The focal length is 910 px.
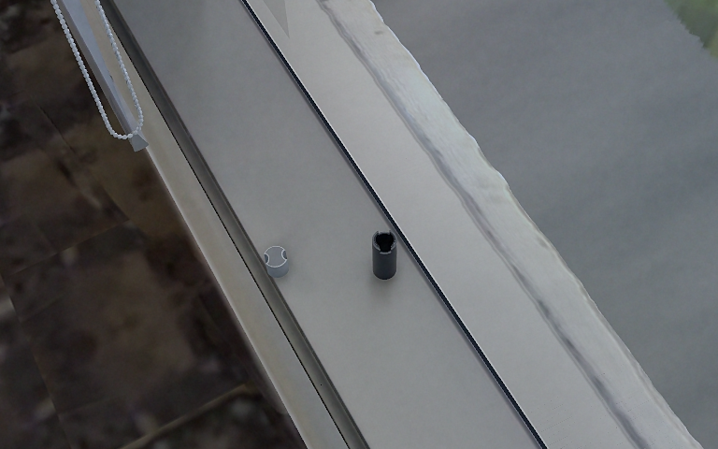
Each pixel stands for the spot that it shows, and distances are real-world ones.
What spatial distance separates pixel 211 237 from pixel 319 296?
2.641 ft

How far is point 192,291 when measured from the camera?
2059 mm

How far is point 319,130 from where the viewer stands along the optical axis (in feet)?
3.227

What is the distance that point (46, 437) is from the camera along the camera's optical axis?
1900 mm

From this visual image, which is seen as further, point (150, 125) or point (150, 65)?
point (150, 125)

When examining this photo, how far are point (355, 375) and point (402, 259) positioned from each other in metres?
0.129

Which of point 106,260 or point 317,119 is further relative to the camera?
point 106,260

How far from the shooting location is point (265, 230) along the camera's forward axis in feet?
3.031

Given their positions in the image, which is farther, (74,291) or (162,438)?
(74,291)

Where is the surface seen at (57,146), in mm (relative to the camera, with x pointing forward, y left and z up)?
(2263, 750, 194)

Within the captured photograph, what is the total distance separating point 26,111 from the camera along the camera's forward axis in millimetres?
2318

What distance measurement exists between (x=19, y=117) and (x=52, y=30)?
0.290m

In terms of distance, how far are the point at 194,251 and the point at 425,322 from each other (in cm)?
131.7

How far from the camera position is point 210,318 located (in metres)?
2.025

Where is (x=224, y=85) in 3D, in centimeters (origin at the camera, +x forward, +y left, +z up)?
(101.6, 15.0, 15.5)

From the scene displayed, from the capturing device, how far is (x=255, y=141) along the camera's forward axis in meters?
0.978

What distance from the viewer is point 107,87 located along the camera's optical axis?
981 millimetres
